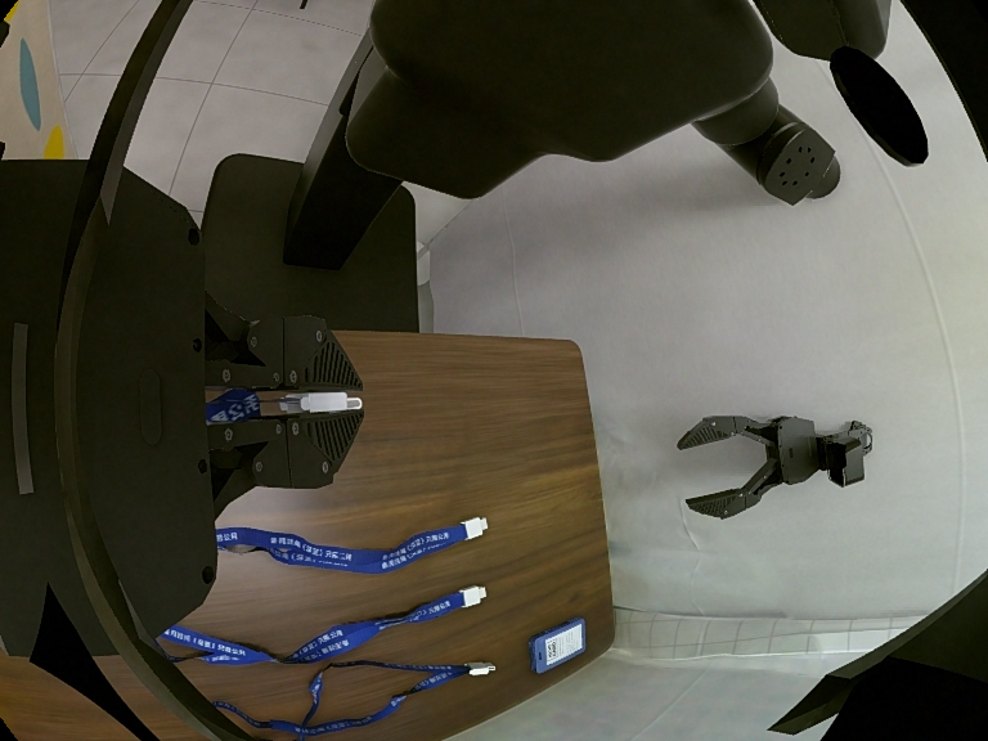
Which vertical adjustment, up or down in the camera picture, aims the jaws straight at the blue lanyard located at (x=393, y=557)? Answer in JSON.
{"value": "down"}

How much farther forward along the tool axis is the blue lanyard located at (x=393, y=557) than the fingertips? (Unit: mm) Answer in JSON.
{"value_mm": 274}

